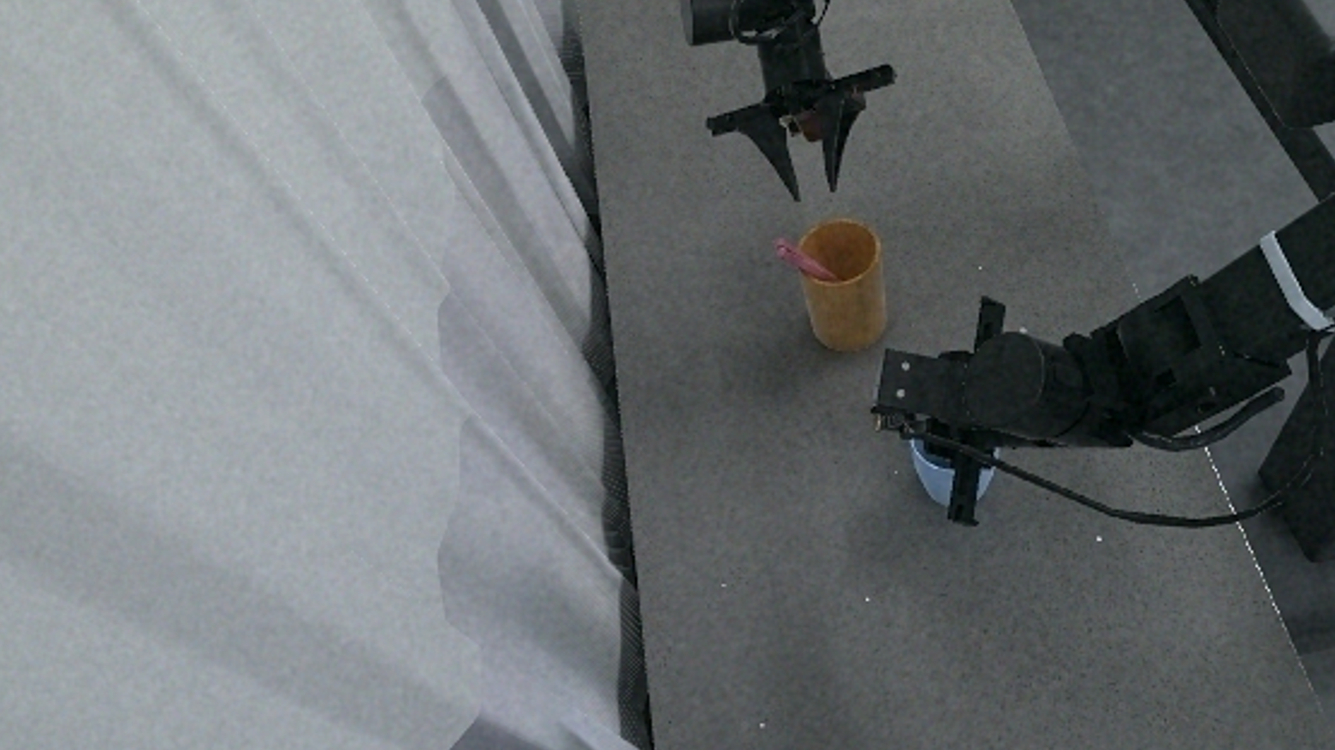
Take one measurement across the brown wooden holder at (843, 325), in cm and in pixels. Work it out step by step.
Real span: about 14.4 cm
Edge pixels: (836, 219), (848, 350)
Apparent span = sqrt((848 - 836)^2 + (350 - 219)^2) = 132 px
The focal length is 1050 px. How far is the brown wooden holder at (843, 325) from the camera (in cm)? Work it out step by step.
Distance = focal length * real span / apparent span = 1050 * 14.4 / 132 = 114.5 cm
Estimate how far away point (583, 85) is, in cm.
169.9
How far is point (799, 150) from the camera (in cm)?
128.9
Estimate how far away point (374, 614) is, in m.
0.548
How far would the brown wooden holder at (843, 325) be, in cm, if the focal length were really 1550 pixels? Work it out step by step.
Distance = focal length * real span / apparent span = 1550 * 14.4 / 132 = 169.1 cm
